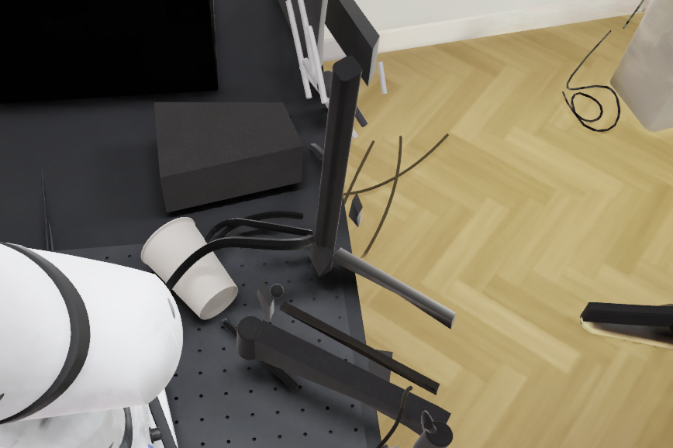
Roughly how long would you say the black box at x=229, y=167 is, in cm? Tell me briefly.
It measures roughly 19.1 cm.
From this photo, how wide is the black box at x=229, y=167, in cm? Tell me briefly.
Approximately 13.1 cm.
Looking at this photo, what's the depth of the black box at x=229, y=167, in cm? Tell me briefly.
99.2 cm from the camera.
